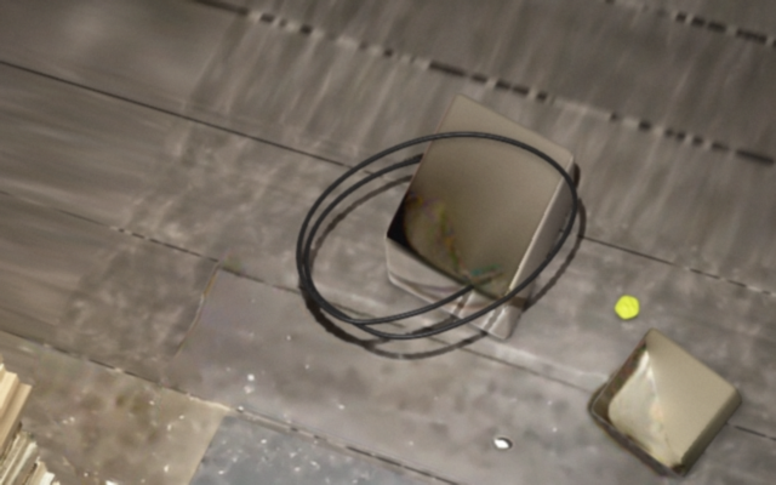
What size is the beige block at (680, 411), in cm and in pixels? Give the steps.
Physical size ≈ 12.7 cm
Edge pixels: (620, 366), (715, 437)
Size in the image = √((715 − 620)² + (437 − 366)²) = 119 px
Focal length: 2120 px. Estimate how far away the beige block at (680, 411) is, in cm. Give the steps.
Distance from the camera = focal length × physical size ÷ size in the image = 2120 × 12.7 ÷ 119 = 226.3 cm
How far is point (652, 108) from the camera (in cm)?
255.4
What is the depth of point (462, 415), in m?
2.319
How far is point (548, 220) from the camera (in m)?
2.371
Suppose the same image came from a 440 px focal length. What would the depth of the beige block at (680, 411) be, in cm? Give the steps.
Distance from the camera = focal length × physical size ÷ size in the image = 440 × 12.7 ÷ 119 = 47.0 cm
